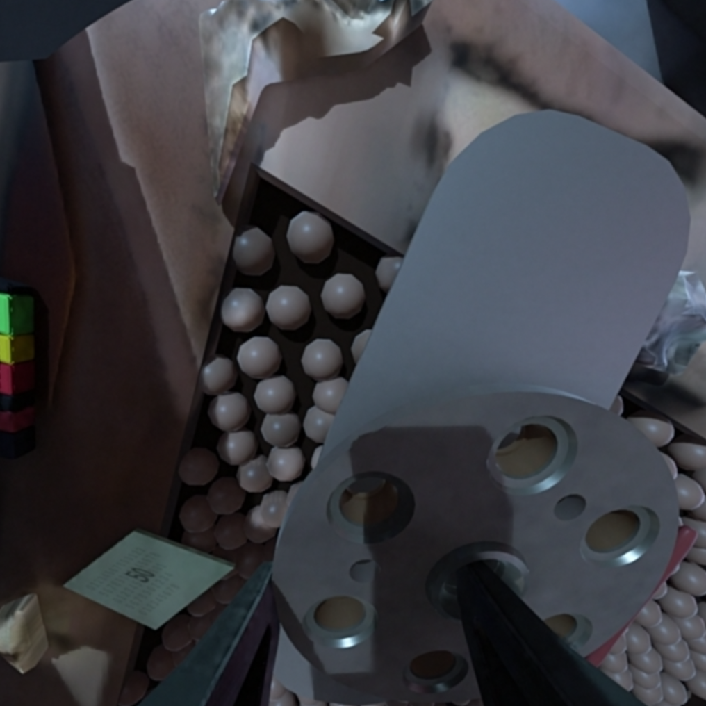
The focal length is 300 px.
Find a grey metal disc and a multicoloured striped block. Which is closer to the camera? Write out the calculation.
Grey metal disc: pixel (583, 518), depth ≈ 8.1 cm
Multicoloured striped block: pixel (1, 377), depth ≈ 12.3 cm
Depths: 8.1 < 12.3
Closer to the camera: grey metal disc
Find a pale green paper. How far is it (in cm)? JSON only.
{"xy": [145, 562], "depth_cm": 16.4}
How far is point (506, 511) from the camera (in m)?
0.078
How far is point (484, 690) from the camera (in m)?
0.072
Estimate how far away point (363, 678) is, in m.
0.098
